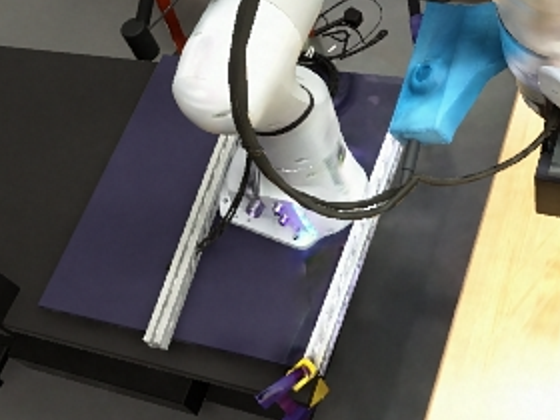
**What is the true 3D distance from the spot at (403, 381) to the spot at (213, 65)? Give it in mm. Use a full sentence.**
The Euclidean distance from the spot at (403, 381) to the spot at (213, 65) measures 1139 mm.

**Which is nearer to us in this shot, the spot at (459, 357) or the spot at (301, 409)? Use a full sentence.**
Between the spot at (459, 357) and the spot at (301, 409), the one that comes first in depth is the spot at (459, 357).

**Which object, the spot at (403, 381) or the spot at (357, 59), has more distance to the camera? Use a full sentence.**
Between the spot at (403, 381) and the spot at (357, 59), the one lying at greater depth is the spot at (357, 59).

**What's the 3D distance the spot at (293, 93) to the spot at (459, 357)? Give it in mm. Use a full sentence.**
As the crow flies, the spot at (293, 93) to the spot at (459, 357) is 331 mm.

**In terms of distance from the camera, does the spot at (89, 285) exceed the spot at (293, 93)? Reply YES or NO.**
YES

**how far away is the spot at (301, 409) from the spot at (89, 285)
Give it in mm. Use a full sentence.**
A straight line from the spot at (89, 285) to the spot at (301, 409) would be 374 mm long.

